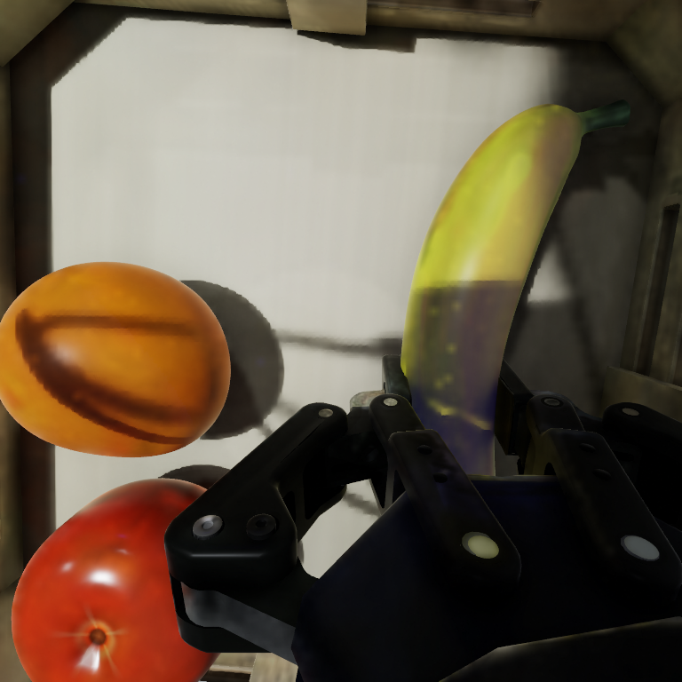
### Compute the depth of the yellow banana at (513,177) in camera coordinates. [centimeters]
13.0 centimeters

### Compute the depth of the orange fruit at (158,387) in camera coordinates. [centimeters]
13.1 centimeters

### Compute the depth of the point at (429,646) in camera coordinates. [centimeters]
6.1 centimeters

### Compute the depth of the point at (479,500) in camera coordinates. [centimeters]
8.0 centimeters

